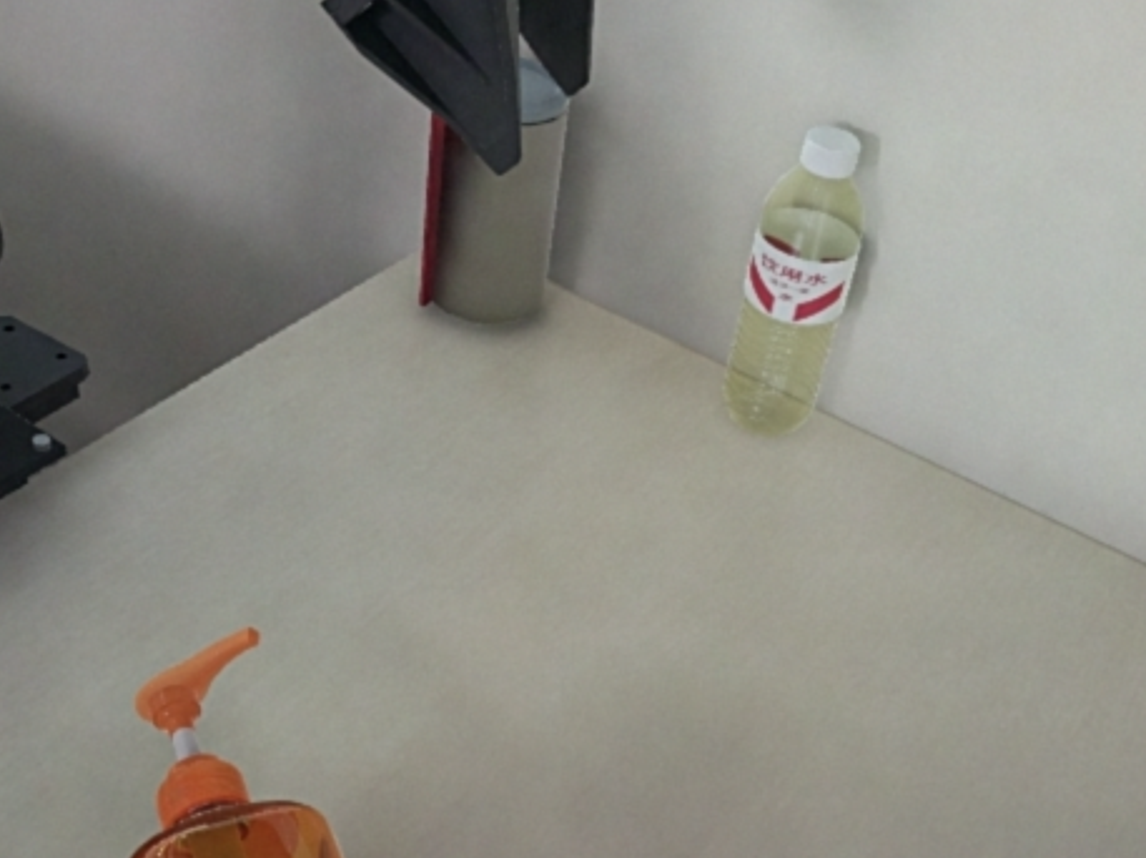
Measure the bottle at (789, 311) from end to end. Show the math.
True span ≈ 19.1 cm
Endpoints: (759, 433), (836, 128)
Apparent span = √((836 - 759)² + (433 - 128)²) = 315 px
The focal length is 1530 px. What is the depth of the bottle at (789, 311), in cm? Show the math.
Depth = focal length · true span / apparent span = 1530 · 19.1 / 315 = 92.8 cm
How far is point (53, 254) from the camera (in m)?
1.343
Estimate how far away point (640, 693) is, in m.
0.781
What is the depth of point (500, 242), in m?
0.961
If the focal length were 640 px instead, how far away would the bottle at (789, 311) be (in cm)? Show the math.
Depth = focal length · true span / apparent span = 640 · 19.1 / 315 = 38.8 cm
